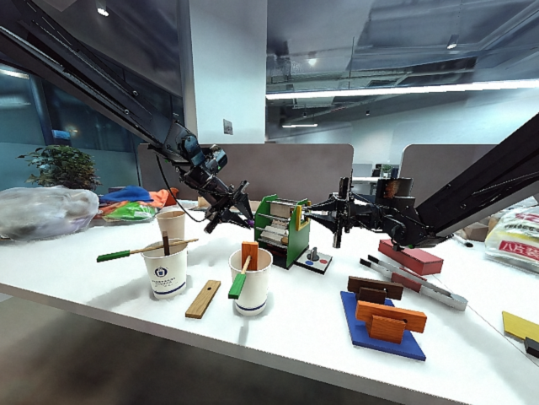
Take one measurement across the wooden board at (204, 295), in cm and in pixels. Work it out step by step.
Actual span ≈ 7.8 cm
Opposite edges: (191, 318), (214, 280)
Apparent span = √((214 - 191)² + (318 - 280)²) = 44 px
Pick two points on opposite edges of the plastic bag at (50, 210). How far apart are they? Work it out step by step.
Actual span ≈ 15.3 cm
Opposite edges: (49, 187), (52, 236)
Apparent span = √((52 - 49)² + (236 - 187)²) = 49 px
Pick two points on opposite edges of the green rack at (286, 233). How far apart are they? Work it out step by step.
Actual span ≈ 19.4 cm
Opposite edges: (271, 195), (299, 266)
Apparent span = √((299 - 271)² + (266 - 195)²) = 76 px
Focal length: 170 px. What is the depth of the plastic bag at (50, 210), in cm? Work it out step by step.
Distance from the camera = focal length × actual span / apparent span = 170 × 15.3 / 49 = 53.1 cm
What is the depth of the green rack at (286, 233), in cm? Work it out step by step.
Distance from the camera = focal length × actual span / apparent span = 170 × 19.4 / 76 = 43.4 cm
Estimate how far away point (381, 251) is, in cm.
48.2
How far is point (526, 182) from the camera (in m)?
0.164
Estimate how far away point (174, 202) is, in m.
0.970
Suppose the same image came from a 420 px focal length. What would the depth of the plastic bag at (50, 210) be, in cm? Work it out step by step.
Distance from the camera = focal length × actual span / apparent span = 420 × 15.3 / 49 = 131.1 cm
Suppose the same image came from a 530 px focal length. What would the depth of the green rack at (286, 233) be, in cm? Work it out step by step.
Distance from the camera = focal length × actual span / apparent span = 530 × 19.4 / 76 = 135.3 cm
